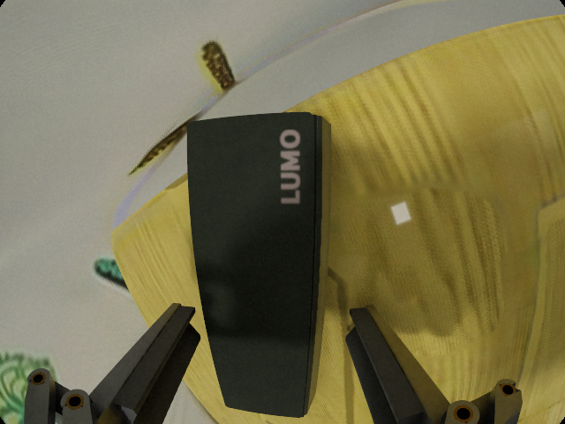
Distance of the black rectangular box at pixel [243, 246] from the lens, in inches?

3.5 in

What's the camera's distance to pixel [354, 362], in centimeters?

8.6 cm

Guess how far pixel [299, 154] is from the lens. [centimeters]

7.9 cm

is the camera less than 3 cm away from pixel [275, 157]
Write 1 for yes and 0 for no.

0

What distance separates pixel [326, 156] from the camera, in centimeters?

8.7 cm

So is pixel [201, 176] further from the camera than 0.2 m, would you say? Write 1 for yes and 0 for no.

0

